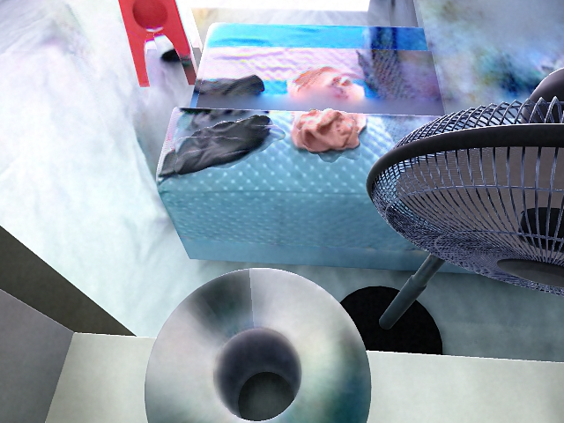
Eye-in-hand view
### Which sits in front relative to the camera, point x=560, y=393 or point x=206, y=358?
The nearer one is point x=206, y=358.

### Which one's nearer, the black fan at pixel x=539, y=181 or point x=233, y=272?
The nearer one is point x=233, y=272.

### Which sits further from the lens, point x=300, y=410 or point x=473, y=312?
Probably point x=473, y=312.

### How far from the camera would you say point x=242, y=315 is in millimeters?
Roughly 108 mm.

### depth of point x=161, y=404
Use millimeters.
Depth: 97 mm.

